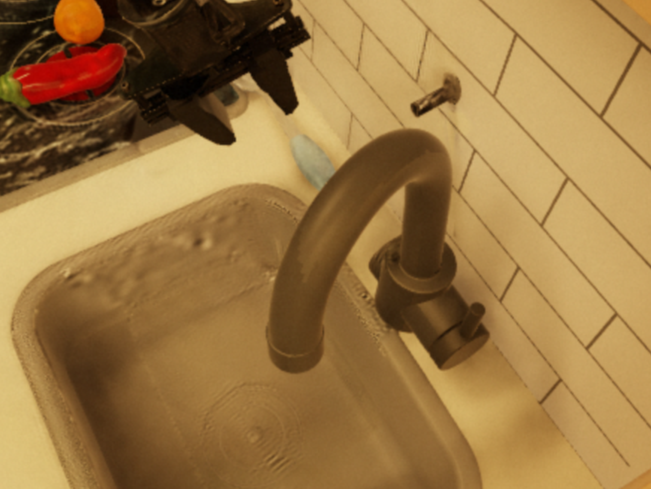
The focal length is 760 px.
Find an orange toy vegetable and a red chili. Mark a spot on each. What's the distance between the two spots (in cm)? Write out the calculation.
Orange toy vegetable: pixel (82, 27), depth ~ 50.8 cm
Red chili: pixel (14, 85), depth ~ 47.6 cm
Offset across the image ~ 5.5 cm
Depth offset = 50.8 - 47.6 = 3.2 cm
Straight-line distance = sqrt(offset across the image**2 + depth offset**2) = sqrt(5.5**2 + 3.2**2) = 6.4 cm
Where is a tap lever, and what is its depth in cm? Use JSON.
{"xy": [462, 343], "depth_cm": 37.8}
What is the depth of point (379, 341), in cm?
41.9
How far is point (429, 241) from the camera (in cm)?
36.1
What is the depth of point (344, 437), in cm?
46.0
